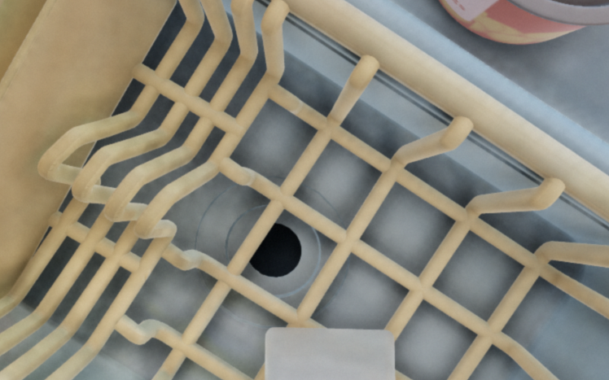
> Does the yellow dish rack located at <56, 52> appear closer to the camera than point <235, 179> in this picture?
Yes.
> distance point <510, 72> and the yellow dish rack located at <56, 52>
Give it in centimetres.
Best guess: 12.9 centimeters.
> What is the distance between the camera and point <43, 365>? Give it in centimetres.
The depth is 20.4 centimeters.
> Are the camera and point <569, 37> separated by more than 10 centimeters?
Yes.
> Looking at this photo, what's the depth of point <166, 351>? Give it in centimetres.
22.7 centimeters, roughly.
